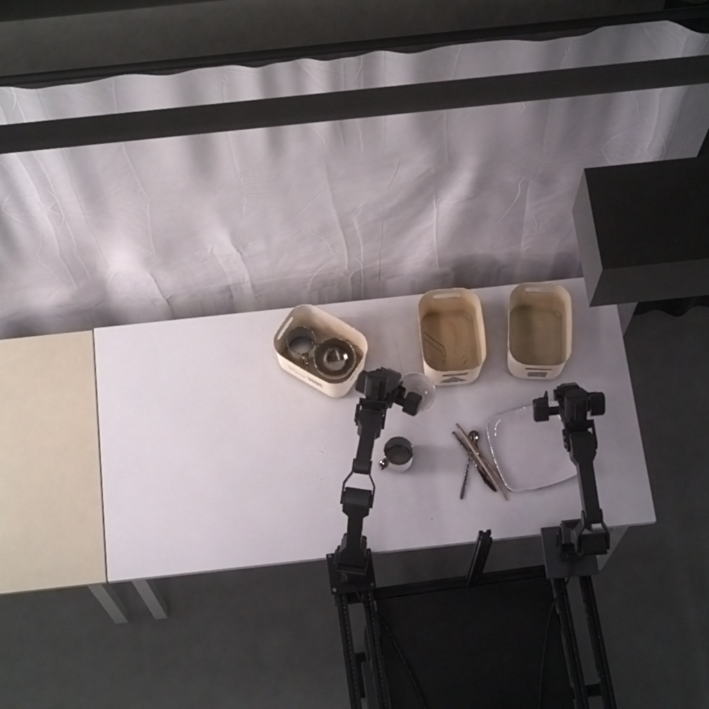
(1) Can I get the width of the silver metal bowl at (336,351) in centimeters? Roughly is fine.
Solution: 12 cm
